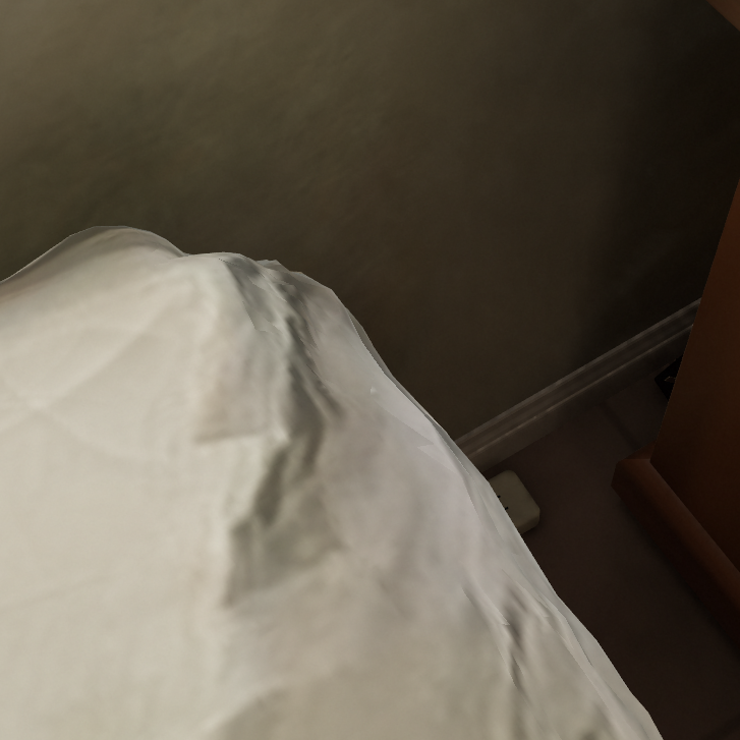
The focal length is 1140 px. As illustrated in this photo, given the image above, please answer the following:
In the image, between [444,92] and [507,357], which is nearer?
[444,92]

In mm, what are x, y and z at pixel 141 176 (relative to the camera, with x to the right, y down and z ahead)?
(-109, -93, 550)

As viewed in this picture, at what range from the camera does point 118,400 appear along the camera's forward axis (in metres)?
0.364

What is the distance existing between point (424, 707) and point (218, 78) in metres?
0.327

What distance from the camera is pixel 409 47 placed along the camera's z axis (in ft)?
1.906

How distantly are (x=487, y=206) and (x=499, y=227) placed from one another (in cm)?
3.2

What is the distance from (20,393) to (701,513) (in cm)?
65.1

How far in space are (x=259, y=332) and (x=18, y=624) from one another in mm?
116

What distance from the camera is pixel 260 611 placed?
323mm

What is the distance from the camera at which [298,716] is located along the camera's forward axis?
0.309m

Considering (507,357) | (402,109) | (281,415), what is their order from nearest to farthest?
1. (281,415)
2. (402,109)
3. (507,357)

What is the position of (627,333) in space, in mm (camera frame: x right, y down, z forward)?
(231, -33, 1023)

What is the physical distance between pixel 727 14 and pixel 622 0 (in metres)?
0.162

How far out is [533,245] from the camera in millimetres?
808

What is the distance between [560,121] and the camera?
27.77 inches

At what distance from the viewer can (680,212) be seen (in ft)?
2.924

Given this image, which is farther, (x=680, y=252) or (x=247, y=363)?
(x=680, y=252)

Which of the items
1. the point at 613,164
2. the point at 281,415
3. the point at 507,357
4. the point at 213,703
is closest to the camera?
the point at 213,703

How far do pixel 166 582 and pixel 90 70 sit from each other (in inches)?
9.85

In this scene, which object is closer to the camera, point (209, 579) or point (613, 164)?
point (209, 579)

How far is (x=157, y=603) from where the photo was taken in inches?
12.97

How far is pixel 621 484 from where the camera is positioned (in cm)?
97.3

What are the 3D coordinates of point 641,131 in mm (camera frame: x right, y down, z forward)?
(182, -159, 767)
